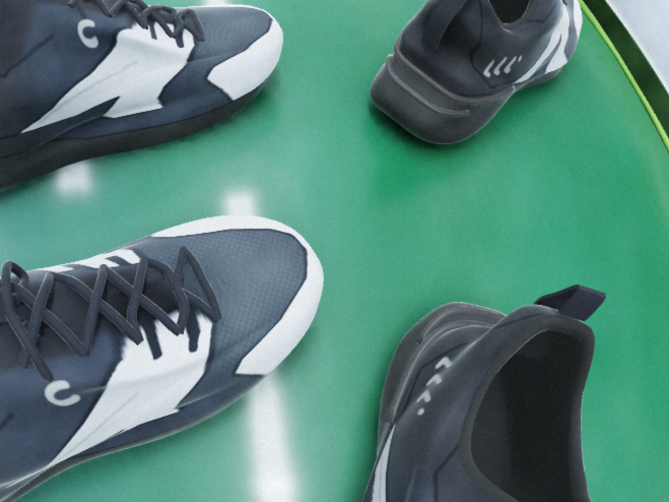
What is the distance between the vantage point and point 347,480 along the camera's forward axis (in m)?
0.204

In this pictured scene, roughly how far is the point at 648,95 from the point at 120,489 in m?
0.463

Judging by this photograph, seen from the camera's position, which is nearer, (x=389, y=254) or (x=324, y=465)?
(x=324, y=465)

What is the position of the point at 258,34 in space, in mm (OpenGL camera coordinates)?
(-38, 118, -251)

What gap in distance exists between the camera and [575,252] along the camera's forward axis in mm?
275

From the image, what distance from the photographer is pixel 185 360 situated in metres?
0.159

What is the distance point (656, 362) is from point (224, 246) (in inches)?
10.09

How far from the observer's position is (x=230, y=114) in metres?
0.271

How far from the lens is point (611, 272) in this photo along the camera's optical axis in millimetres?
274

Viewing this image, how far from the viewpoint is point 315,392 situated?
21.9cm

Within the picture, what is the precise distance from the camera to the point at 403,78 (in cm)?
26.3

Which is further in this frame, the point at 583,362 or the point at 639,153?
the point at 639,153

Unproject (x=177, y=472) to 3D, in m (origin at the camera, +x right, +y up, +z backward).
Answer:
(-0.068, -0.097, -0.194)

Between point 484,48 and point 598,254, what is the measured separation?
0.139m

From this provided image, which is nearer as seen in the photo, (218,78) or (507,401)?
(507,401)

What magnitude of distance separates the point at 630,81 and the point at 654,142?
0.063 m

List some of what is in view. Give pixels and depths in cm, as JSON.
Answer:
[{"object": "black shoe", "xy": [495, 44], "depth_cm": 23.7}]

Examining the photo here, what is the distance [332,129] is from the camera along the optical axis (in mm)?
285
